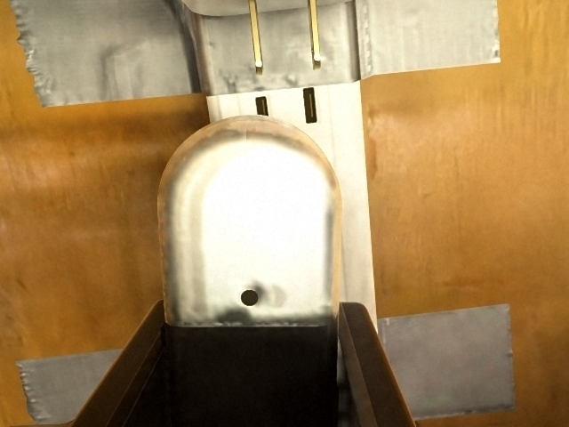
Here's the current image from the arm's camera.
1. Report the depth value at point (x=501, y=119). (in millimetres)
Somewhere near 138 millimetres.
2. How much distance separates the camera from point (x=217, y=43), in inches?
Looks like 4.1 inches.
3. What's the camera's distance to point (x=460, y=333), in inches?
6.1 inches, roughly.
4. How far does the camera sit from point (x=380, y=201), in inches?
Maybe 5.7 inches.
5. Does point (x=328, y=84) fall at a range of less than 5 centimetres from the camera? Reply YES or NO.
NO
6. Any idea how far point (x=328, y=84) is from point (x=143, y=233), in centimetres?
The distance is about 8.3 centimetres.
